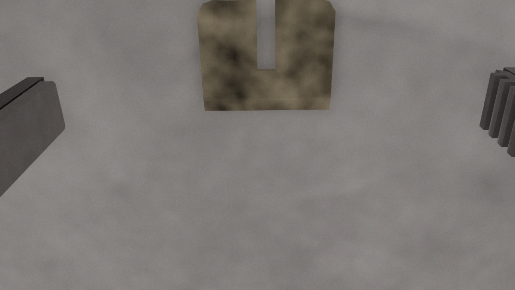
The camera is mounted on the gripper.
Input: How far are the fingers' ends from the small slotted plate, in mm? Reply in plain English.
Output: The small slotted plate sits 57 millimeters from the gripper's fingertips.
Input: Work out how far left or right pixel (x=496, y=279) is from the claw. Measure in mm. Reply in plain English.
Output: The horizontal offset in the image from the tool tip to pixel (x=496, y=279) is 99 millimeters right.
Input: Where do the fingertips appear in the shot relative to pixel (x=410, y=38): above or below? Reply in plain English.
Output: The fingertips appear below pixel (x=410, y=38) in the shot.
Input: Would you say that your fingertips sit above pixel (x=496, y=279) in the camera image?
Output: Yes.
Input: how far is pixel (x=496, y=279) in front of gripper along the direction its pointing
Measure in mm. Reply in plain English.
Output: Depth-wise, along the approach, pixel (x=496, y=279) lies in front of the fingers by 56 millimeters.
